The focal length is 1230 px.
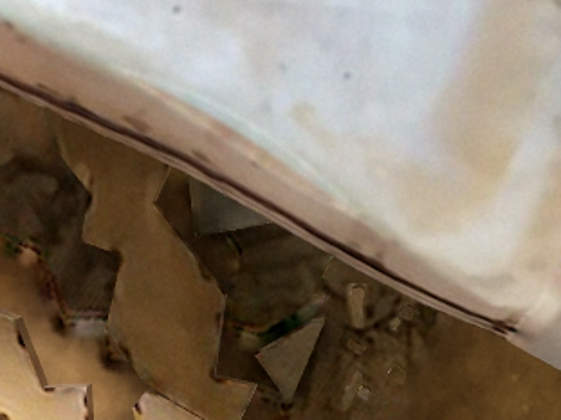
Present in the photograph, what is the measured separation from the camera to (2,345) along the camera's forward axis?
2.285 feet

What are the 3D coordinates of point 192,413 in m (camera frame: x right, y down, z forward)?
(-0.049, 0.114, 0.700)

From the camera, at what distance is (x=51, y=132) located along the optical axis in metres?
0.707

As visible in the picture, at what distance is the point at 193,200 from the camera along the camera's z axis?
2.331 feet

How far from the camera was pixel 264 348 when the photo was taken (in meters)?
0.719

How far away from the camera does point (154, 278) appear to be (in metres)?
0.701

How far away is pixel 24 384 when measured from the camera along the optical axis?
0.696m

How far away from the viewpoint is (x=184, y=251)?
700 mm

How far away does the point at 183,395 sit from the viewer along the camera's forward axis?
70.0 centimetres

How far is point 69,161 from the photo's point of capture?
0.706 m
